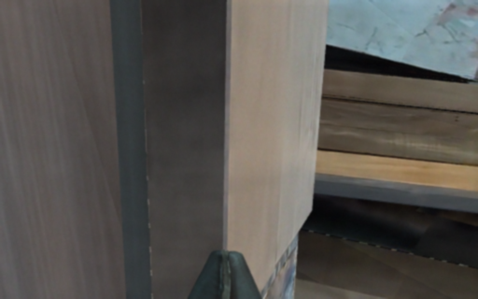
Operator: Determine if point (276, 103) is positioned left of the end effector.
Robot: no
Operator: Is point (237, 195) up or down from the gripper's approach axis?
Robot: down
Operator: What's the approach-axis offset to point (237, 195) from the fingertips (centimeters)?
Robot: 4.8 cm
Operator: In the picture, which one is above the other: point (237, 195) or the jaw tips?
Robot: point (237, 195)
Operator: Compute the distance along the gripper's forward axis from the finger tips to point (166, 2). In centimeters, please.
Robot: 6.2 cm
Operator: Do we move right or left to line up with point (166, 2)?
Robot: left
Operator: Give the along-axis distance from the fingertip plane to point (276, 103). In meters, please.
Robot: 0.085 m
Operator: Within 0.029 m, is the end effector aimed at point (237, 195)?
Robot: yes
